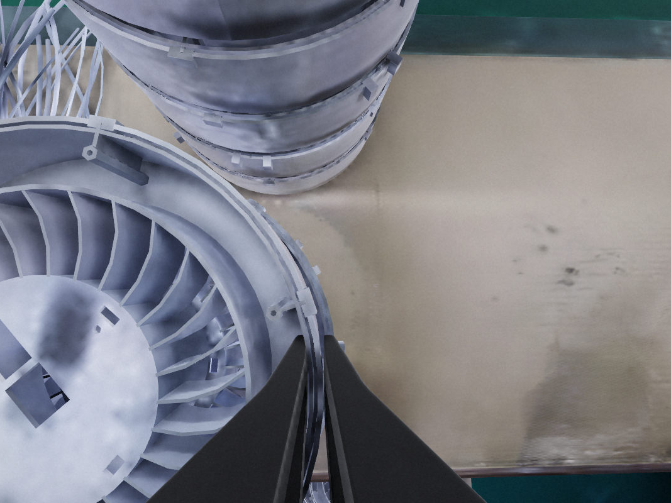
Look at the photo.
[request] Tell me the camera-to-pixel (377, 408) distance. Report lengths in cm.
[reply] Roughly 6.7 cm.
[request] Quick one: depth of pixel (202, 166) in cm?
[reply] Pixel (202, 166) sits about 10.2 cm away.
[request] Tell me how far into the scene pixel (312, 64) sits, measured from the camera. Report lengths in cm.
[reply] 12.4 cm.
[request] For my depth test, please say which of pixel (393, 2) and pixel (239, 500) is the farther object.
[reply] Pixel (393, 2), by depth.
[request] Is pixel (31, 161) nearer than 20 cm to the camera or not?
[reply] yes
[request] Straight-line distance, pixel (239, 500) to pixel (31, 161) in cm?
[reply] Roughly 13.7 cm in a straight line.
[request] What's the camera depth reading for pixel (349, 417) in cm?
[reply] 6.4 cm or so.
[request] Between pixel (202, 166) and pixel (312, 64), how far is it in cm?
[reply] Roughly 5.6 cm.
